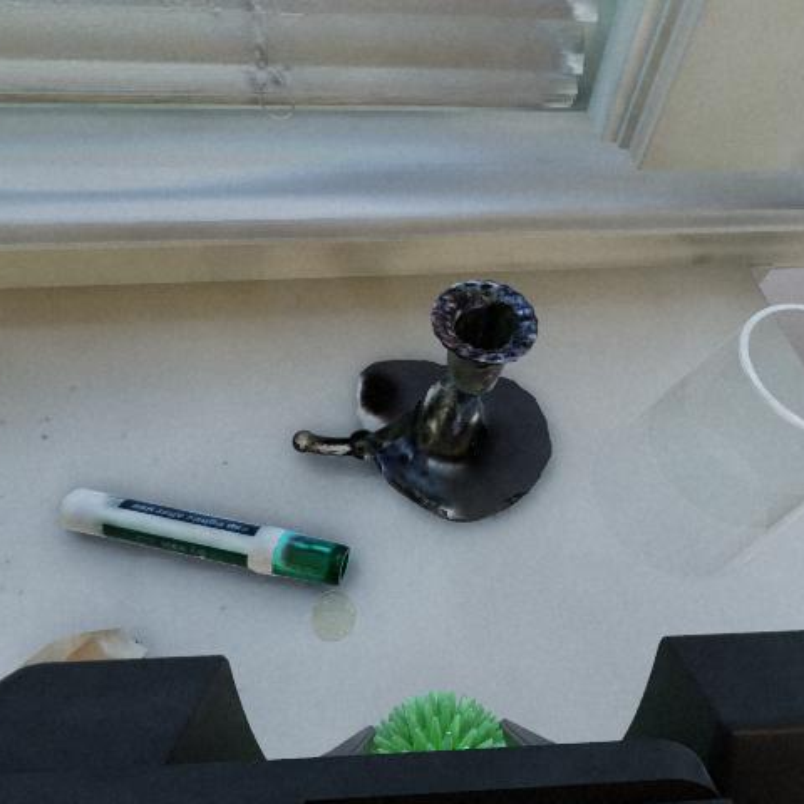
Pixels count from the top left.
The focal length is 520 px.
How far to the left or right of where the gripper is pointing is the dark candlestick?
=> The left/right gap between the gripper fingers and the dark candlestick measures 30 mm right.
am i left of the green marker seen at <245, 553>
Write 1 for yes and 0 for no.
=> 0
How far is it from the fingertips to the clear glass gem?
=> Straight-line range from the fingertips to the clear glass gem: 80 mm.
How far is the clear cup seen at <773, 464> from my fingertips?
=> The gap between the jaw tips and the clear cup seen at <773, 464> is about 134 mm.
